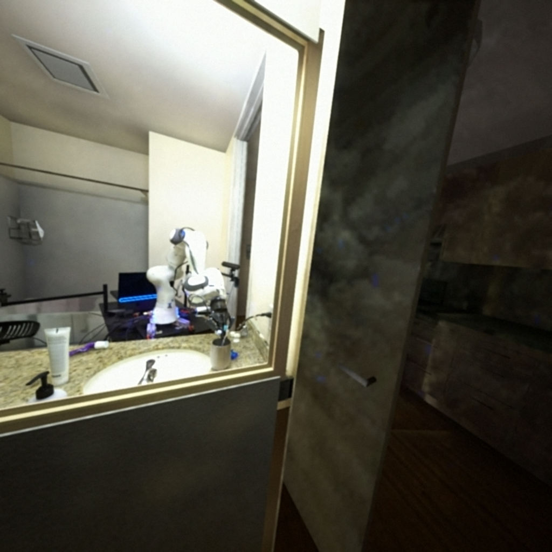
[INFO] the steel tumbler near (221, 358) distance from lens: 76.1 cm
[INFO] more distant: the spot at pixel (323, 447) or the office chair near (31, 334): The office chair near (31, 334)
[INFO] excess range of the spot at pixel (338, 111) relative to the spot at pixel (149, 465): 28.3 cm
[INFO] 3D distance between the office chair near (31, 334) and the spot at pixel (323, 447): 233.8 cm
